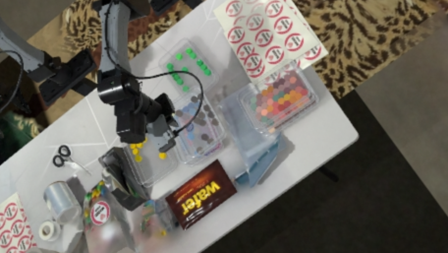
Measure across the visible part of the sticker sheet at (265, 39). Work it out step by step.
Actual size ≈ 19.7 cm
Edge pixels: (237, 57), (299, 18)
Size in pixels = √((299 − 237)² + (57 − 18)²) = 73 px
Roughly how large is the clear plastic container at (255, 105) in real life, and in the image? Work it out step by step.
Actual size ≈ 17.0 cm
Edge pixels: (244, 113), (302, 75)
Size in pixels = √((302 − 244)² + (113 − 75)²) = 69 px
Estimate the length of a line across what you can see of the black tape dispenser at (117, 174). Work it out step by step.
Actual size ≈ 17.7 cm
Edge pixels: (106, 151), (135, 209)
Size in pixels = √((135 − 106)² + (209 − 151)²) = 65 px
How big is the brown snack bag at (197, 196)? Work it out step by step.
Actual size ≈ 17.7 cm
Edge pixels: (174, 214), (227, 175)
Size in pixels = √((227 − 174)² + (214 − 175)²) = 66 px
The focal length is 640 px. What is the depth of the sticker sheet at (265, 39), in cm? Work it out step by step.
Distance from the camera = focal length × actual size / size in pixels = 640 × 19.7 / 73 = 172.7 cm
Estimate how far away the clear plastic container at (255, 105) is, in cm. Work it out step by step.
Distance from the camera = focal length × actual size / size in pixels = 640 × 17.0 / 69 = 157.7 cm
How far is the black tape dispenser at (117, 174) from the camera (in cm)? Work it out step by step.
Distance from the camera = focal length × actual size / size in pixels = 640 × 17.7 / 65 = 174.3 cm
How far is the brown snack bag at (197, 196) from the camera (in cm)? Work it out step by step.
Distance from the camera = focal length × actual size / size in pixels = 640 × 17.7 / 66 = 171.6 cm
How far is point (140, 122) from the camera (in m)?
1.475
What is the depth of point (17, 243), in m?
1.900
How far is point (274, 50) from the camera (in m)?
1.722
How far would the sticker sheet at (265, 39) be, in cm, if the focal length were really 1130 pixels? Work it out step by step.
Distance from the camera = focal length × actual size / size in pixels = 1130 × 19.7 / 73 = 304.9 cm
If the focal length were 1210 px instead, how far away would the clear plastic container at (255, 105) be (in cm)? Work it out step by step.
Distance from the camera = focal length × actual size / size in pixels = 1210 × 17.0 / 69 = 298.1 cm
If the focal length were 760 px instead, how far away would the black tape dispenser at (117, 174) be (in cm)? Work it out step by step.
Distance from the camera = focal length × actual size / size in pixels = 760 × 17.7 / 65 = 207.0 cm
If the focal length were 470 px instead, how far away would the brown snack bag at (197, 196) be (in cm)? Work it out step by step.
Distance from the camera = focal length × actual size / size in pixels = 470 × 17.7 / 66 = 126.0 cm
